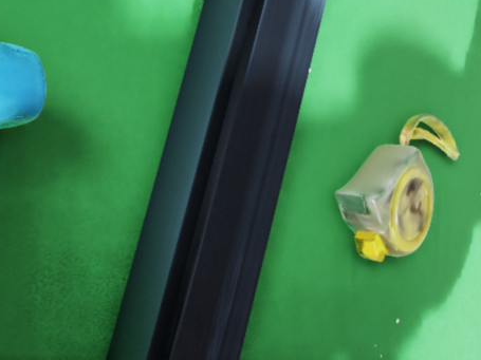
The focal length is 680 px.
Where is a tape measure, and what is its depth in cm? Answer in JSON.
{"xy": [388, 183], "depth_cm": 38.6}
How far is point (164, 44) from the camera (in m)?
0.30
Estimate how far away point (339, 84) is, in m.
0.39
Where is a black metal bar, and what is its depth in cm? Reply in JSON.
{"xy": [213, 328], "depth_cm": 28.7}
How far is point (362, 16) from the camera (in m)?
0.40
